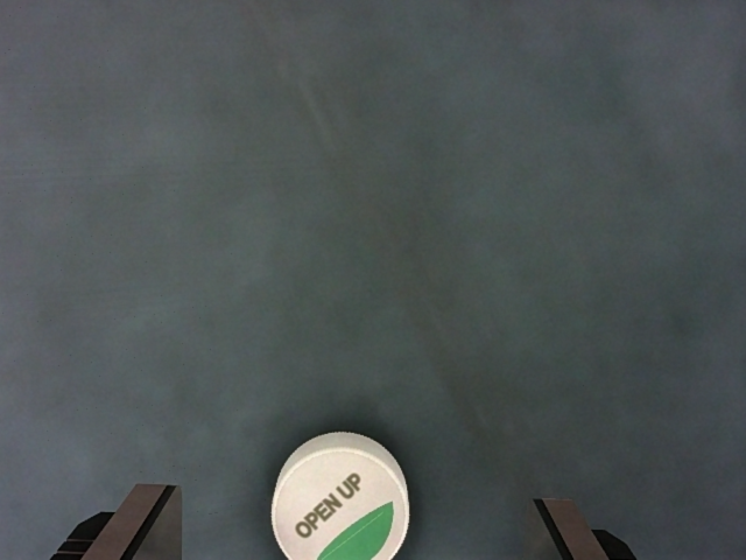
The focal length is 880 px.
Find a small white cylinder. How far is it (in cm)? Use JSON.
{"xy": [314, 489], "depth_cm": 19.3}
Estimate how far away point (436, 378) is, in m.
0.207
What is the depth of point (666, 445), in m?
0.209
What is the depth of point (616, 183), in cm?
20.5
